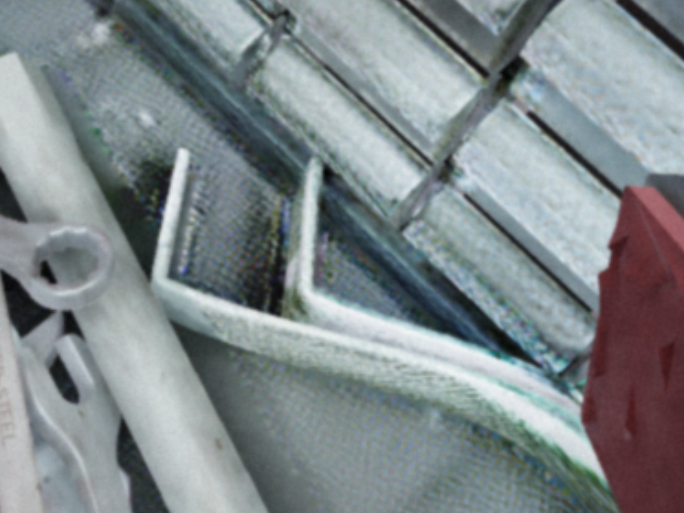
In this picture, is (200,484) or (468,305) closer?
(200,484)

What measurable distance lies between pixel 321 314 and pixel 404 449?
45 millimetres

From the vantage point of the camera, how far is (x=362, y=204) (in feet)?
0.895

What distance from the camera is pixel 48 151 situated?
0.817 feet

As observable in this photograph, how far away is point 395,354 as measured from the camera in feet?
0.793

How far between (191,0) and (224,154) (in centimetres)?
5.0

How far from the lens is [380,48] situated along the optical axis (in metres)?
0.207

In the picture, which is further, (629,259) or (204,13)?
(204,13)

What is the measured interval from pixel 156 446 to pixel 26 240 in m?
0.057

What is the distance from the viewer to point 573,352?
23.1cm

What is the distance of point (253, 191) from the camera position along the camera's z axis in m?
0.280

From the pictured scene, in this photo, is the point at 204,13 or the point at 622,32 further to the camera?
the point at 204,13

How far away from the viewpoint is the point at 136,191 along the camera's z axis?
10.72 inches

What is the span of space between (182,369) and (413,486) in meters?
0.069

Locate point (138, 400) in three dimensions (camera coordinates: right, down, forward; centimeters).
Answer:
(-4.8, 3.4, 23.1)

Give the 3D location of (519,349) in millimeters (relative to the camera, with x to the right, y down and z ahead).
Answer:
(48, 25, 263)

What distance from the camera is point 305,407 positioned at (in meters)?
0.258
